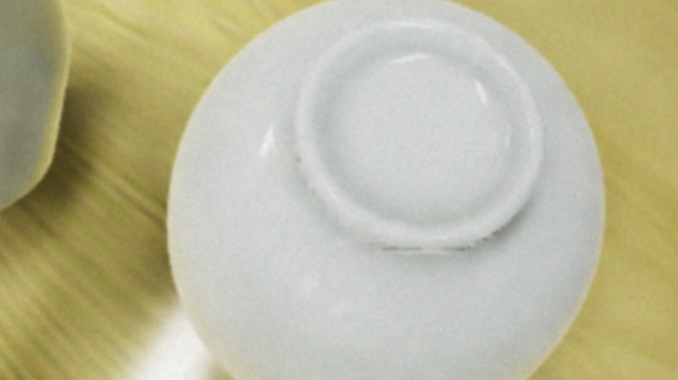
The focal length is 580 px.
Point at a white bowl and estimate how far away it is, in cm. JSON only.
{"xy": [300, 223], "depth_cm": 11.3}
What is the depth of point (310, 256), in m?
0.113
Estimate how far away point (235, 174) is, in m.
0.118
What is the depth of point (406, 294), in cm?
11.3
